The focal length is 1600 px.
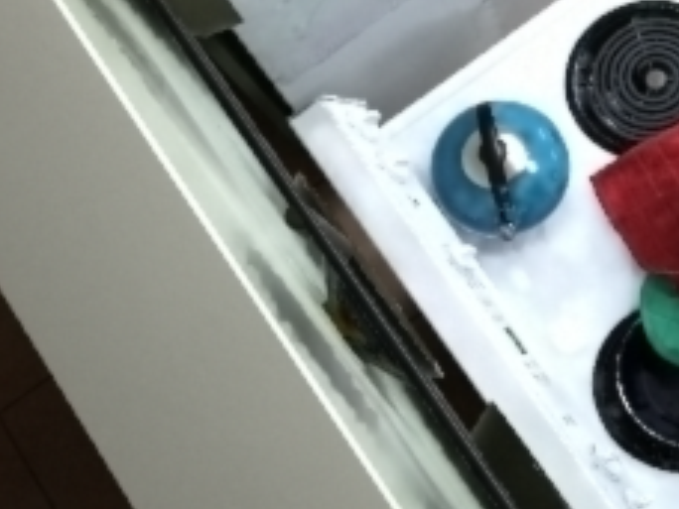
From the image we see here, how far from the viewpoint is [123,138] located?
45.55 inches

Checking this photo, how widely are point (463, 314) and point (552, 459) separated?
0.221m

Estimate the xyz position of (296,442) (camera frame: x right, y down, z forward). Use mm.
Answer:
(-29, 127, 1086)

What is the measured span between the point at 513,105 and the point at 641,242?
0.269 m

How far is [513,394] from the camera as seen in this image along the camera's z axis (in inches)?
81.71

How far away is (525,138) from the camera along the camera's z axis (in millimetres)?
2278

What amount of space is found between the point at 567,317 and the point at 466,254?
9.29 inches

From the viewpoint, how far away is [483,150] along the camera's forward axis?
219.8cm

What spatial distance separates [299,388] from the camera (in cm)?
109.3

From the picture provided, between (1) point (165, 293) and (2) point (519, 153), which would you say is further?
(2) point (519, 153)

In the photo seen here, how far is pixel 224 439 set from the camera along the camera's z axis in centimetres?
109.6

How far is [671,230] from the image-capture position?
7.620ft

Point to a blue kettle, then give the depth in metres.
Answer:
[531,197], 2.273 metres

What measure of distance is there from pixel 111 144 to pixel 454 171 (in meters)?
1.183

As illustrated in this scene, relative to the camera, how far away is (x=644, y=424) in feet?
7.329

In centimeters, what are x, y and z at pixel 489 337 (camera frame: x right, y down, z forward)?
(19.5, 10.9, 209.8)
